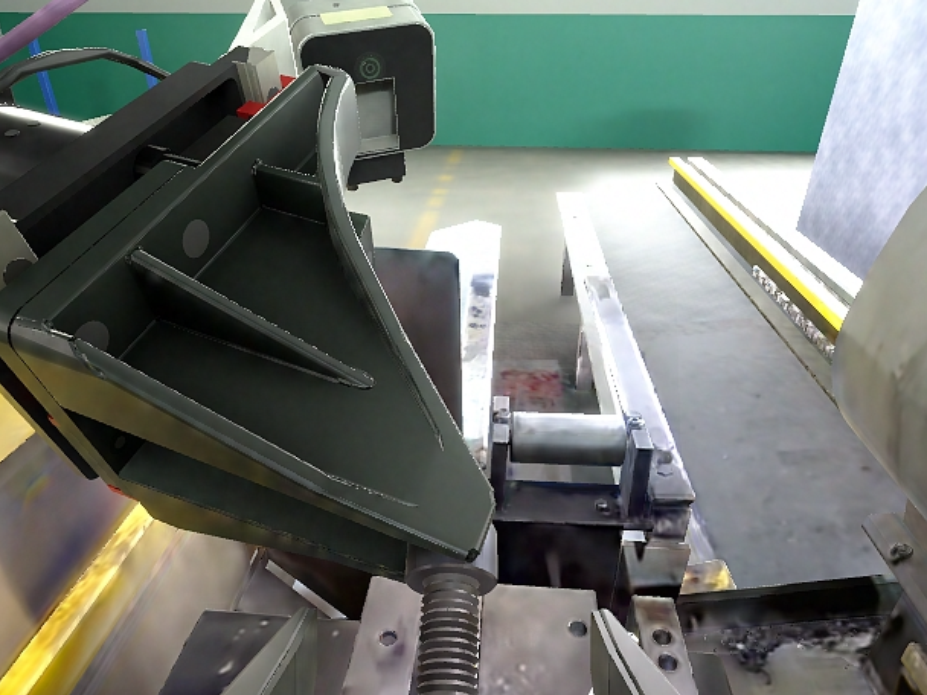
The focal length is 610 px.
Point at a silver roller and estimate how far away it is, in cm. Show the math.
Pixel: (564, 435)
Edge pixels: (567, 464), (569, 414)
Apparent size = √((569 − 567)² + (464 − 414)²) = 50 px
True size ≈ 5.0 cm
Depth = focal length × true size ÷ apparent size = 610 × 5.0 ÷ 50 = 61.0 cm
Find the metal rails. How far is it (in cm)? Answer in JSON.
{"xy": [628, 365], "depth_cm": 81.1}
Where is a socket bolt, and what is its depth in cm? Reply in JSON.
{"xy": [456, 590], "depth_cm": 9.9}
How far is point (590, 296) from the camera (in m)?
0.985
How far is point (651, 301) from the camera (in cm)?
171.4
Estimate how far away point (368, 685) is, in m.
0.258
